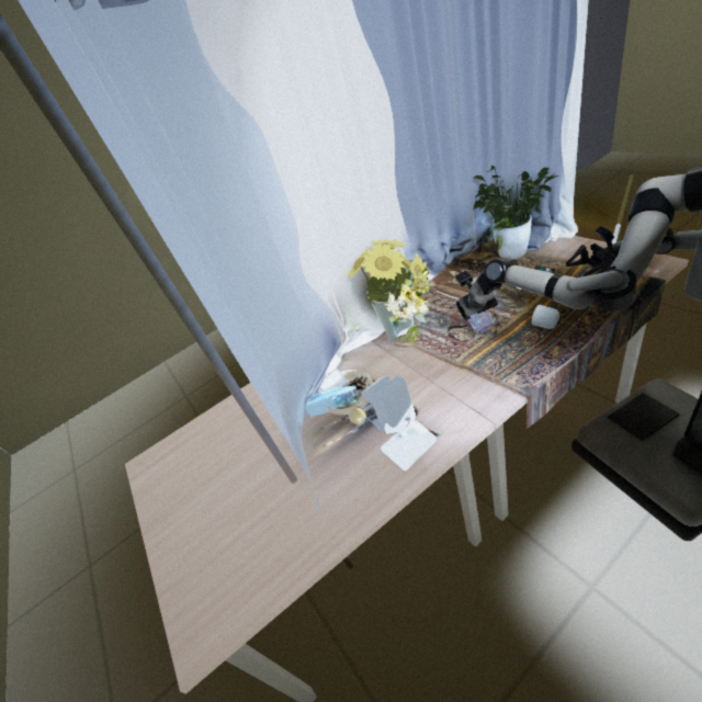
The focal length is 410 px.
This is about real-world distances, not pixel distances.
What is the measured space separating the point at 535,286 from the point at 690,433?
2.936ft

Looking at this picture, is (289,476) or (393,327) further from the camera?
(393,327)

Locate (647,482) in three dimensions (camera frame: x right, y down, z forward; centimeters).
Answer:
(105.1, 46.4, 144.6)

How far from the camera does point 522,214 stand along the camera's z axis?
1.606 m

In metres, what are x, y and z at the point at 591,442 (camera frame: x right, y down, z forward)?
(0.954, 0.363, 1.616)

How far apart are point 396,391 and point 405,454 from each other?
18.1 centimetres

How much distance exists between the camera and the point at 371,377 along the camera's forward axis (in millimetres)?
1376

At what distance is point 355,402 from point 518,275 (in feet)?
2.040

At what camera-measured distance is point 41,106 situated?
512 millimetres

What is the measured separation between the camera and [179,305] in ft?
2.403

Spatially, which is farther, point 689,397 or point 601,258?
point 689,397

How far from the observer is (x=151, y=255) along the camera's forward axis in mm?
668

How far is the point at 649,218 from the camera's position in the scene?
3.072ft

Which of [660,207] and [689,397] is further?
[689,397]

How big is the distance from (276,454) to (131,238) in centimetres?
64.8

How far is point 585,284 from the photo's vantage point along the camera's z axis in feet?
3.106

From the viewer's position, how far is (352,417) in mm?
1264
